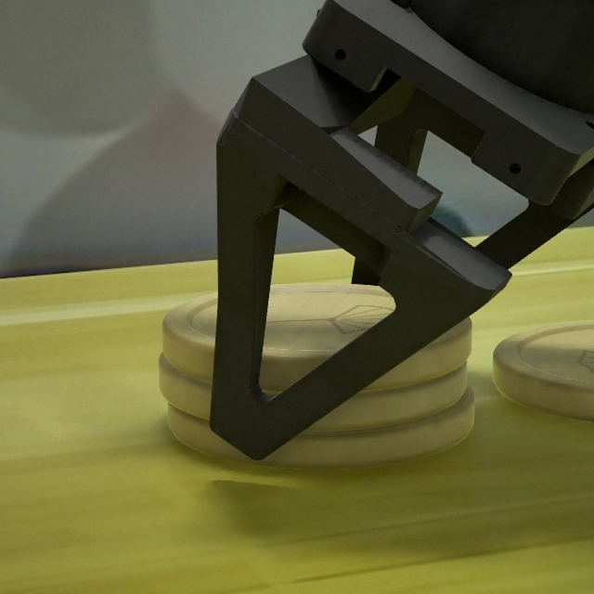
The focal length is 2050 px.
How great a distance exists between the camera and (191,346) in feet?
1.604

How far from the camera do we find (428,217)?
0.439m

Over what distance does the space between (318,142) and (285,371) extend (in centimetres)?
7.0

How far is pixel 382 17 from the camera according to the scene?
17.63 inches

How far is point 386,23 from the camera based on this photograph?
445mm

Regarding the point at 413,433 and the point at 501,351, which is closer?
the point at 413,433

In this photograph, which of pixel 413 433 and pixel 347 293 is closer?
pixel 413 433

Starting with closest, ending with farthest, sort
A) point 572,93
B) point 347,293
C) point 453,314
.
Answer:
point 453,314, point 572,93, point 347,293

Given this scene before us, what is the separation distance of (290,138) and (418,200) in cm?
3.0

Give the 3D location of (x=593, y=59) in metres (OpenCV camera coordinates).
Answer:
(0.066, -0.052, 0.454)

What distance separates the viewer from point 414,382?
484 millimetres

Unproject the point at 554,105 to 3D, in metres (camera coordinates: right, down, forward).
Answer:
(0.057, -0.043, 0.456)

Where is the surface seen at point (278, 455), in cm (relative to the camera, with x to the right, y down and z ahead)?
(-0.4, 3.7, 48.2)

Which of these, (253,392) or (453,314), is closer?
(453,314)

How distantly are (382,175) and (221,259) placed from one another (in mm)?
44

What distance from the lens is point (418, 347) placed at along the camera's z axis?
1.432 ft

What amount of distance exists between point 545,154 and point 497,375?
0.124 meters

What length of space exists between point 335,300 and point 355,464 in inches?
2.53

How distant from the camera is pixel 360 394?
0.479 m

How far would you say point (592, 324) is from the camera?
0.580 metres

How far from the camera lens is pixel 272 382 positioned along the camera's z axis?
477 mm

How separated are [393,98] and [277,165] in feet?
0.172

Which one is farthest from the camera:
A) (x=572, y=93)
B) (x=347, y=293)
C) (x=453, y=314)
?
(x=347, y=293)
